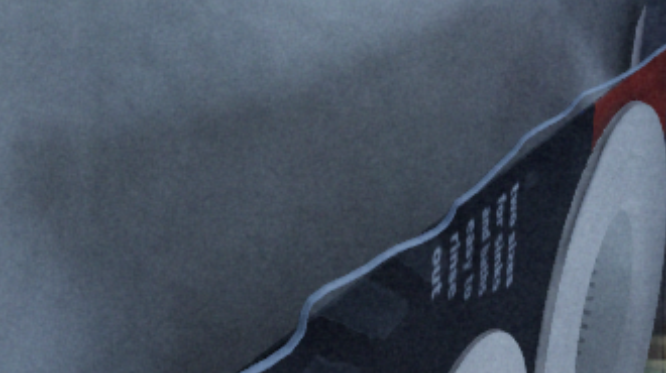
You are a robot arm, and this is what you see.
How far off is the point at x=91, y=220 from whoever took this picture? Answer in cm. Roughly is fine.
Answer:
roughly 19 cm
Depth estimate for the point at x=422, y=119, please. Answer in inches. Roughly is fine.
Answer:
roughly 11 in
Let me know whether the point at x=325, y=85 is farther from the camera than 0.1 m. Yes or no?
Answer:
yes
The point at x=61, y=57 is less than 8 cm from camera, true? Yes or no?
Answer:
no
